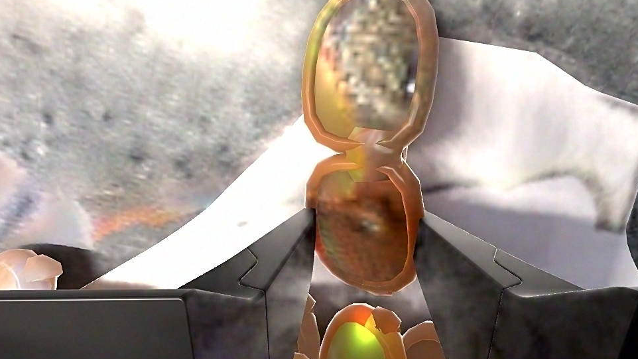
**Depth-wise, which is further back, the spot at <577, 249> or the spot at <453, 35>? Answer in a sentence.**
The spot at <577, 249>, it's more distant.

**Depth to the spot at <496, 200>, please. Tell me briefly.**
Approximately 11.9 centimetres.

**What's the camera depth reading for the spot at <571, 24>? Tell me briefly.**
Somewhere near 9.6 centimetres.

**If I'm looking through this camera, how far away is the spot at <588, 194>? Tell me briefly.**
11.5 centimetres or so.

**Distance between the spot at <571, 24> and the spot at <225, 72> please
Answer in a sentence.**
It's about 12.1 centimetres.

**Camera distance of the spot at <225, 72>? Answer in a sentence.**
It's 11.2 centimetres away.

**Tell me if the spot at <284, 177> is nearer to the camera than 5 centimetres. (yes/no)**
No

